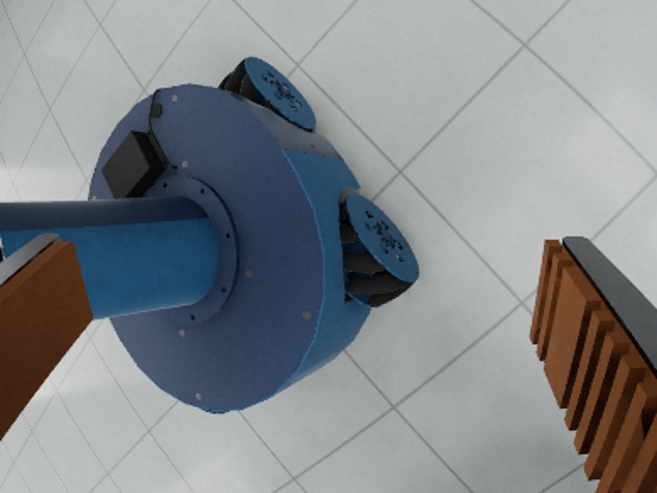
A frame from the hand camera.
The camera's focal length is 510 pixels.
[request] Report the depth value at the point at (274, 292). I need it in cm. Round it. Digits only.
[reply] 77
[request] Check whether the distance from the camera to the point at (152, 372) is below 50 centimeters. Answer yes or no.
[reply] No.
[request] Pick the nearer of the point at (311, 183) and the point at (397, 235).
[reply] point at (311, 183)
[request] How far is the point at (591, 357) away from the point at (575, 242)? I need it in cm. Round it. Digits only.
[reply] 2
